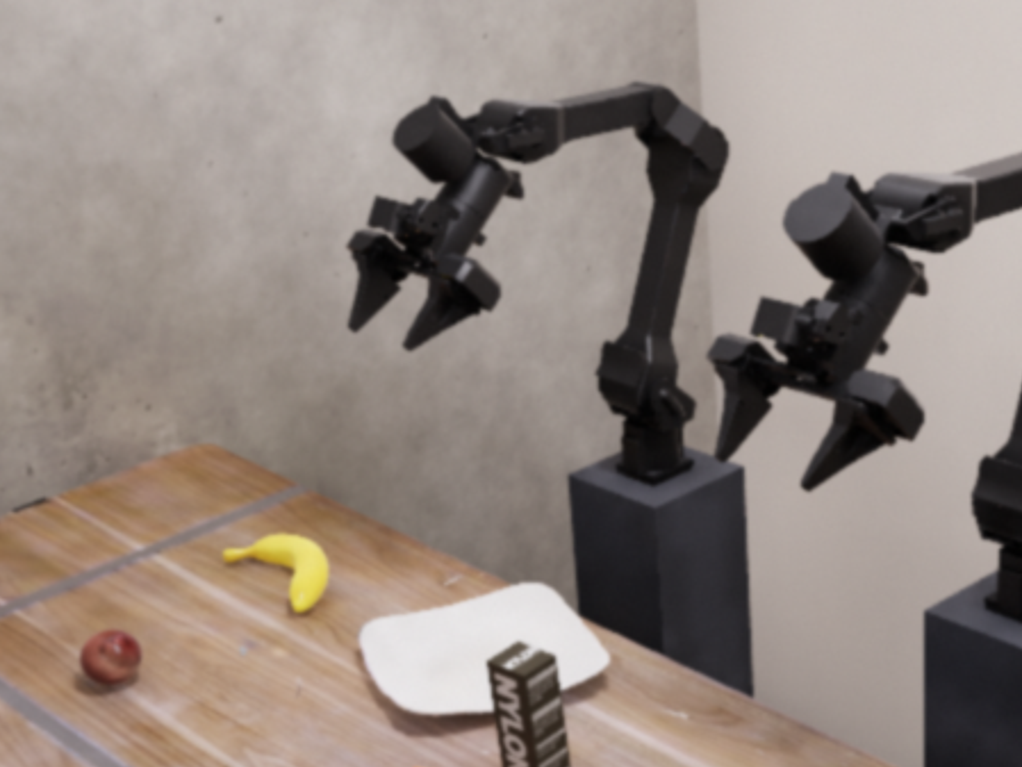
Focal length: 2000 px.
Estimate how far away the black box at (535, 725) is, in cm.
167.6
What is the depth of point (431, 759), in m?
1.761
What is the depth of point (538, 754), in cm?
164.5
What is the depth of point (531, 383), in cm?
281.2
